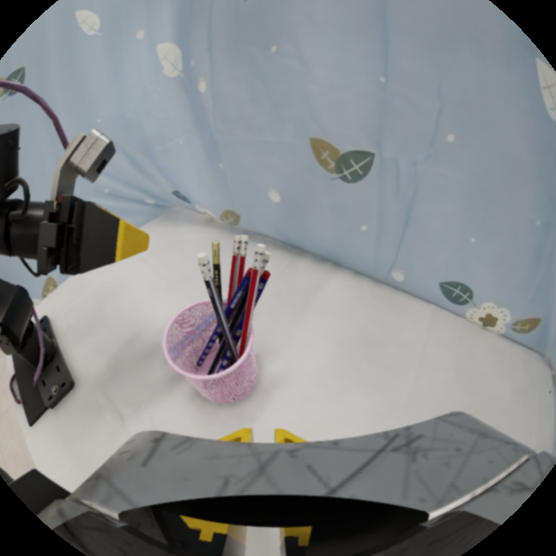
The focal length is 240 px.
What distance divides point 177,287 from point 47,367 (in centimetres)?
28.0

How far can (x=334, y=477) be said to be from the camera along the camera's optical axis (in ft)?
0.041

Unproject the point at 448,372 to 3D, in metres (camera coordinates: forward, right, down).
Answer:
(0.254, 0.238, 0.135)

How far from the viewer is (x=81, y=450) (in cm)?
17.1

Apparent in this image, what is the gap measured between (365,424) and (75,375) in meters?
0.408

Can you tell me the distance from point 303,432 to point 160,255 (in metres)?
0.409

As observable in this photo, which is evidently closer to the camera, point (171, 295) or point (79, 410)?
point (79, 410)

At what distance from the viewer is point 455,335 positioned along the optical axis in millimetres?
296

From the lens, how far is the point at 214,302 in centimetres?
16.9

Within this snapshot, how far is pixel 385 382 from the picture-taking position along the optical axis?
0.850 feet

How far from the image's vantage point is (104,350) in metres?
0.284

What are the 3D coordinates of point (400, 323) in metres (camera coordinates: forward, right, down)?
(0.320, 0.184, 0.070)

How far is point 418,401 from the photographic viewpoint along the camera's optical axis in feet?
0.769

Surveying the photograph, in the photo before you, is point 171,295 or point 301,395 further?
point 171,295

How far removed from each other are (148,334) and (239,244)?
0.220 meters

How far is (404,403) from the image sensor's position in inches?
9.26
